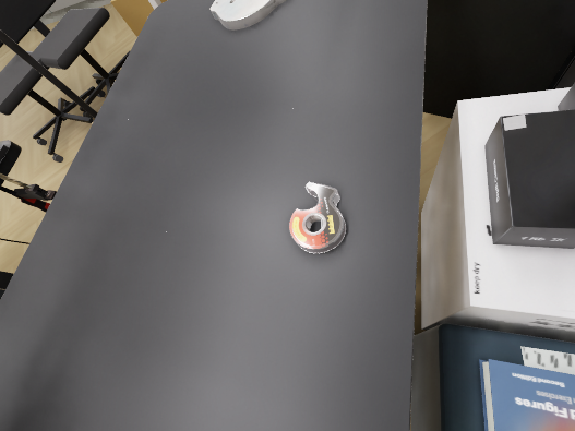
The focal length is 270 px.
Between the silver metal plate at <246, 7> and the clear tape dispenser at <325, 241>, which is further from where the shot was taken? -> the silver metal plate
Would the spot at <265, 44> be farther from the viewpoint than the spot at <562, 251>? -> yes
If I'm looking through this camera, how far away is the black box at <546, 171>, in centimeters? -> approx. 43.7 cm
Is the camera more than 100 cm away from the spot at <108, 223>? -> no
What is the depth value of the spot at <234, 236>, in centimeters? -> approx. 38.6 cm
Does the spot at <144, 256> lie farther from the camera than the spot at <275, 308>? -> yes
